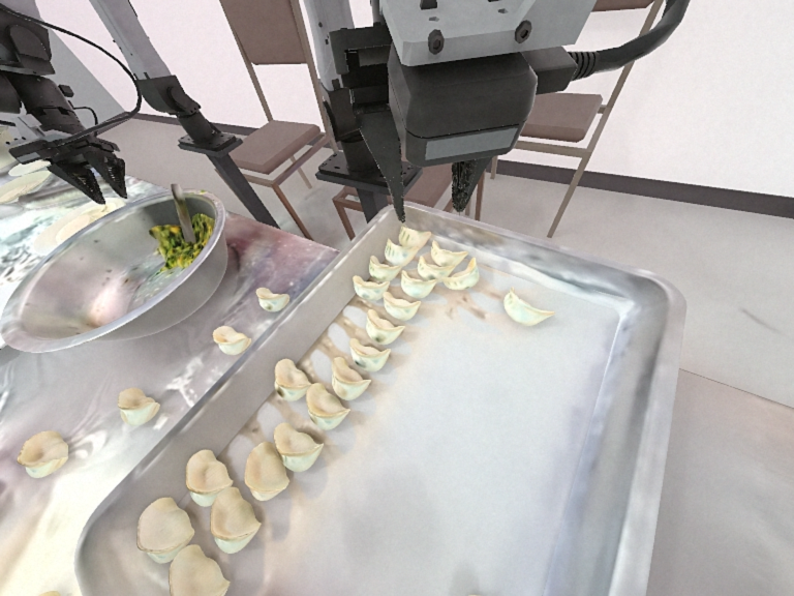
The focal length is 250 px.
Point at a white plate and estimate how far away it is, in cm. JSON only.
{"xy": [44, 246], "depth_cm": 54.2}
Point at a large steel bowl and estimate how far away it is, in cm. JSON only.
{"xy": [87, 287], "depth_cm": 39.3}
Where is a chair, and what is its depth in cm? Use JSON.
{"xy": [559, 116], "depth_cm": 85.6}
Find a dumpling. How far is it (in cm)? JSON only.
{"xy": [521, 310], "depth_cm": 27.4}
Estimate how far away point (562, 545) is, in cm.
18.3
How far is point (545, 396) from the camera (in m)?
0.245
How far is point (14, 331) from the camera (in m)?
0.293
